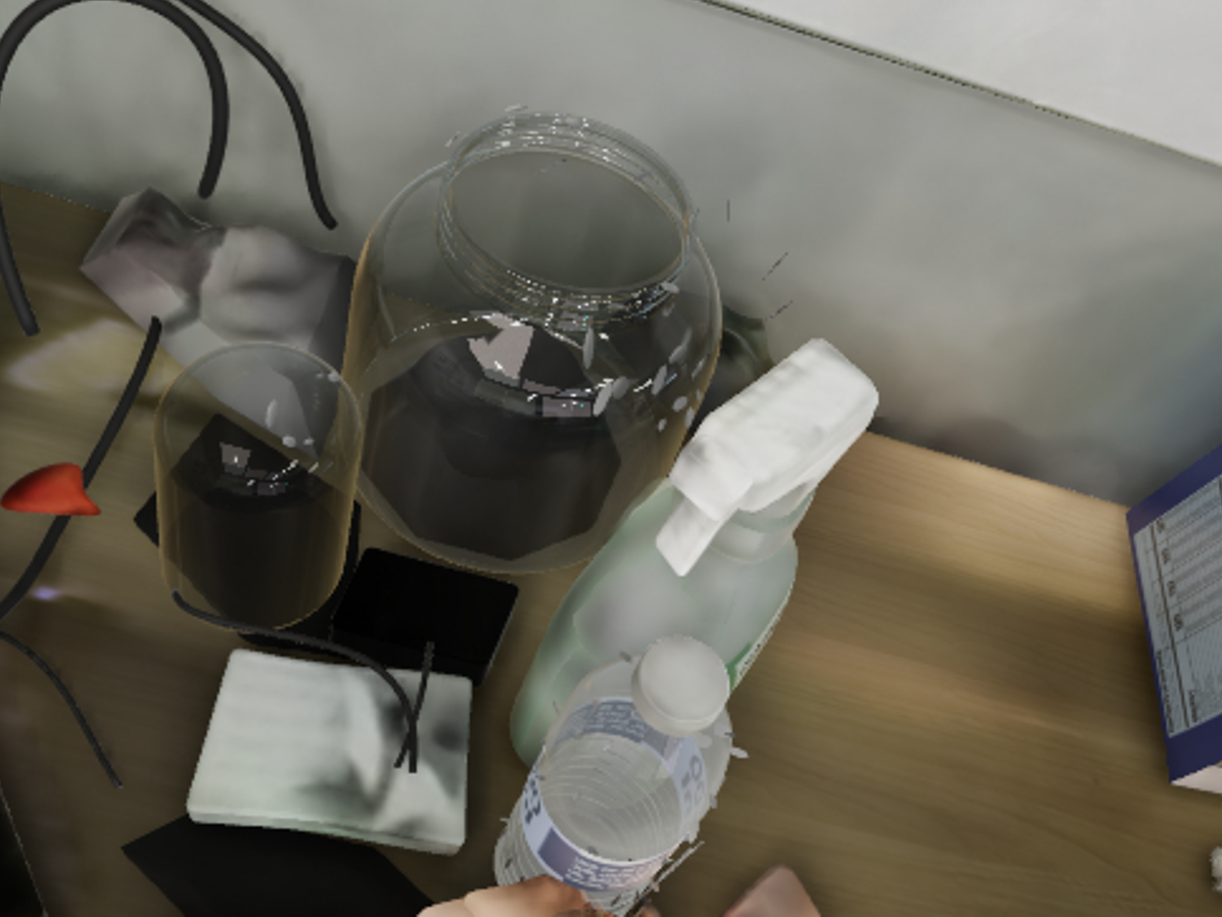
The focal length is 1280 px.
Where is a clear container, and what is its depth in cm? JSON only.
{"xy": [251, 529], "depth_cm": 52.1}
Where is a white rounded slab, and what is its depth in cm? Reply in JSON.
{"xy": [278, 756], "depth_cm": 53.4}
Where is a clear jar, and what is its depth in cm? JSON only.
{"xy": [559, 400], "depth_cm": 54.4}
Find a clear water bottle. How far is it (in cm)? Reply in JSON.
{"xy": [670, 733], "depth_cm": 41.2}
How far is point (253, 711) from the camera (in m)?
0.546
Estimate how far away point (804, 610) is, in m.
0.683
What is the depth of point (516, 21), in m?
0.625
